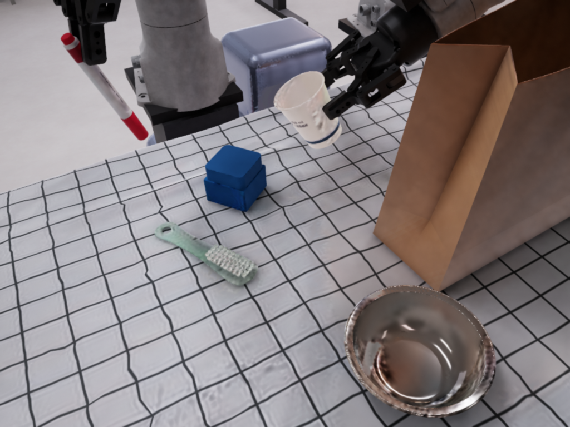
Relative to the camera, the small blue box at pixel (230, 174) sits at a depth of 597 mm.
Seen from the camera, the white paper cup at pixel (308, 97) lies further off than the light green brush at pixel (216, 257) by about 104 mm.
The distance between the lens and the silver metal bowl at pixel (406, 370) is 452 mm.
The surface at (290, 373) has a depth from the camera of 454 mm.
In camera coordinates, the surface at (549, 144) has a depth of 423 mm.
From the silver metal bowl at pixel (406, 370) to the surface at (549, 144) it is 251 mm.
Comparing how far the surface at (355, 86) and the surface at (452, 397) are from the camera, the farther is the surface at (355, 86).
Measured from the camera, the closer of the surface at (377, 374) and the surface at (164, 107) is the surface at (377, 374).
